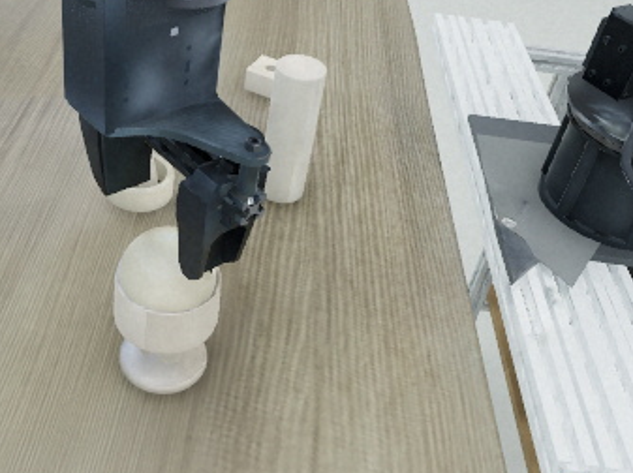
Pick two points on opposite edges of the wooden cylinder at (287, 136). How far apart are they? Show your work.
Physical span ≈ 9.4 cm
Endpoints: (275, 202), (304, 54)
Span in pixels = √((304 - 275)² + (202 - 54)²) = 151 px
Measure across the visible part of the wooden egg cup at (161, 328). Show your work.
Physical span ≈ 4.2 cm
Endpoints: (116, 327), (212, 331)
Span in pixels = √((212 - 116)² + (331 - 327)²) = 96 px
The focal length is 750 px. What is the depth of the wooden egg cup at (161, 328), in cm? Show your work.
Distance = focal length × physical span / span in pixels = 750 × 4.2 / 96 = 32.8 cm
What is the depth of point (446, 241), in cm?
45.4
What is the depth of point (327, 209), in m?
0.468
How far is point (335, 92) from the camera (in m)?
0.584
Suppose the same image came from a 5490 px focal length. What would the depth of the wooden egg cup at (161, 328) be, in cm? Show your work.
Distance = focal length × physical span / span in pixels = 5490 × 4.2 / 96 = 240.2 cm
